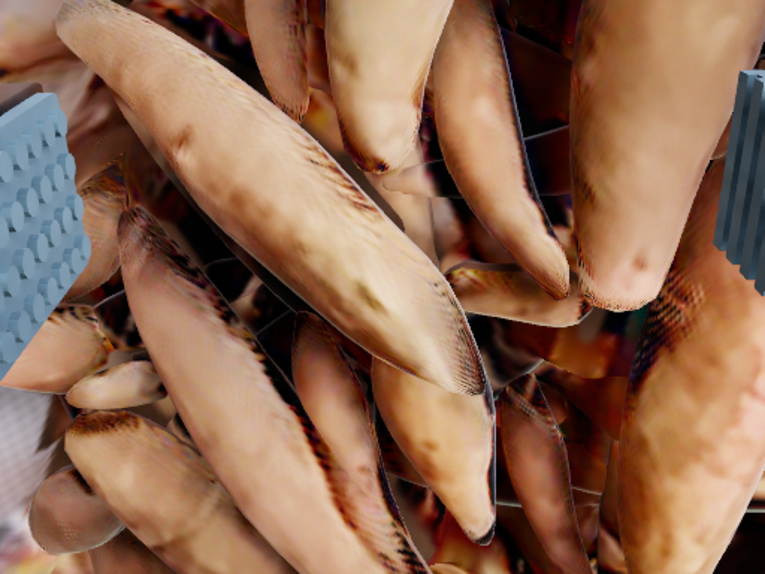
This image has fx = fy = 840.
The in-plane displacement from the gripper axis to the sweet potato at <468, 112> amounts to 1.6 cm right and 1.1 cm down.
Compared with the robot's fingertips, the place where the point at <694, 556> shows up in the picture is lower.
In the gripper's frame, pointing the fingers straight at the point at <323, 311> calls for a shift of 1.4 cm left and 4.5 cm down.
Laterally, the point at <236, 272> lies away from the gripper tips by 4.1 cm left.
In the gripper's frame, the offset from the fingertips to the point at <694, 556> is 6.2 cm right, 9.2 cm down and 2.0 cm forward.
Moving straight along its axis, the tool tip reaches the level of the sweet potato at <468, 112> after 6.2 cm.
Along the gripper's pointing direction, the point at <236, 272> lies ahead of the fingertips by 10.1 cm.
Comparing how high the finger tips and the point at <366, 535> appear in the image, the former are higher.
